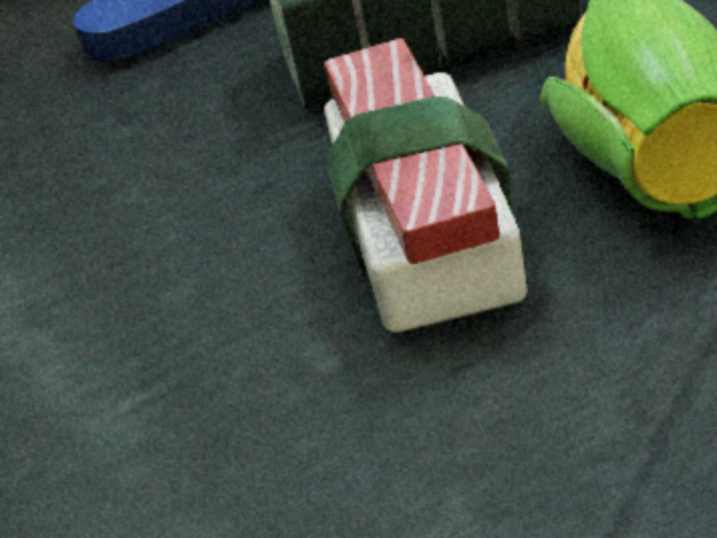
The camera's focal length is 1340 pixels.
- Judging from the image, how far is the point at [425, 117] from the toy corn near [643, 29]?
- 57 millimetres.
- Between the point at [268, 168] and the toy corn near [643, 29], which is at greater depth?
- The point at [268, 168].
- Which lies at a shorter distance from the camera: the point at [506, 53] or the point at [444, 152]?
- The point at [444, 152].
- How far from the camera would you say the striped slab near [460, 206] is?
- 300 millimetres.
- Where along the depth axis is the point at [353, 131], counting from the camera?
- 327 millimetres.
